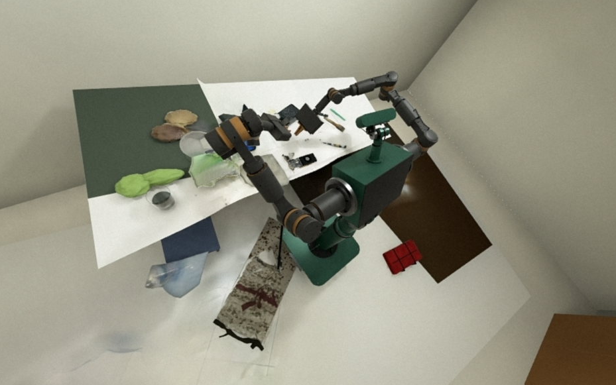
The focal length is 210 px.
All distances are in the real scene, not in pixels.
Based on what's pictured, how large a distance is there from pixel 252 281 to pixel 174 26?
5.296ft

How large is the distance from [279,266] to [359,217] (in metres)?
1.087

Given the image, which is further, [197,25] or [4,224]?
[4,224]

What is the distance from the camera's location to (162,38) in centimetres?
114.9

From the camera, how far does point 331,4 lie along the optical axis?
1479mm

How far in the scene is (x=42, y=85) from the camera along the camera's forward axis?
1.062 meters

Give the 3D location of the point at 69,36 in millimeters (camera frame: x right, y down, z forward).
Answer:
(-1003, -658, 974)

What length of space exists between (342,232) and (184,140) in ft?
3.112

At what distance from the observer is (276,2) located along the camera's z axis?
1288 millimetres

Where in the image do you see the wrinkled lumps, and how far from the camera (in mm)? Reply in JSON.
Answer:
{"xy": [174, 123], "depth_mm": 1123}

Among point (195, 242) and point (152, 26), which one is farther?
point (195, 242)

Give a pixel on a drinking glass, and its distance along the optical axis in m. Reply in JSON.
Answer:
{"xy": [160, 200], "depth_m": 0.932}

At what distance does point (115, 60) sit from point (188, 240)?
1010mm

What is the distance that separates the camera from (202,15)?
1.156 m

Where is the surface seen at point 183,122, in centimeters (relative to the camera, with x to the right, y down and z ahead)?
(-62.8, -35.1, 113.2)

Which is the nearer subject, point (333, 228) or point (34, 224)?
point (333, 228)

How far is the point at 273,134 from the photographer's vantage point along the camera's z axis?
3.282 ft

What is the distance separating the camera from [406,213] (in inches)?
90.27

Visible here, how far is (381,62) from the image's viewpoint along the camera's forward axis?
2367mm
